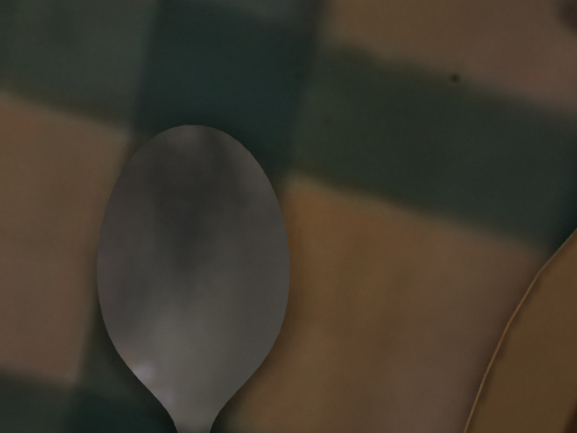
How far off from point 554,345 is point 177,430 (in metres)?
0.080

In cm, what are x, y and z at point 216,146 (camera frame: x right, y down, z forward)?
(-1.5, -1.4, 17.3)

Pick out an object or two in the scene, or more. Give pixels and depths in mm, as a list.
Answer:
- silver spoon [205,233]: 177 mm

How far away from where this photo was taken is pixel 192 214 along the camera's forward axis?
0.176 metres

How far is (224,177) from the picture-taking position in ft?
0.573

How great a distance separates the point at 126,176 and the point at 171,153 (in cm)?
1.0

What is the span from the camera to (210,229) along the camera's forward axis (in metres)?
0.177

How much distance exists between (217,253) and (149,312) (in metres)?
0.019

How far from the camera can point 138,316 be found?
0.175 m

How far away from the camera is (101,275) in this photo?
17.2cm

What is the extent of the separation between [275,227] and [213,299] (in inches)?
0.78

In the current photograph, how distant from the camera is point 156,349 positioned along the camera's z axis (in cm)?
17.5

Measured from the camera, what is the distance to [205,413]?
174mm

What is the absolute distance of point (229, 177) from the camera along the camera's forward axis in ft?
0.573

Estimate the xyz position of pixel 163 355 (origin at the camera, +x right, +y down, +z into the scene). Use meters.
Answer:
(-0.026, 0.029, 0.176)
